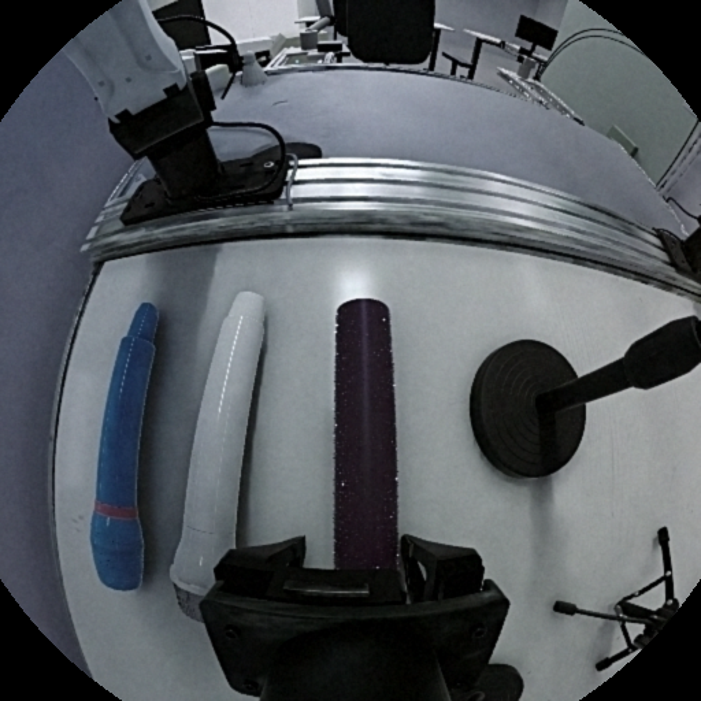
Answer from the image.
please estimate depth for the blue microphone at <122, 526>
130mm
delta depth the grey cone at <253, 75> vs the white microphone at <201, 527>?
259mm
Taking 300mm as the threshold, is the purple glitter microphone at <371, 482> beyond it from the camera? Write 1 for yes and 0 for no.
0
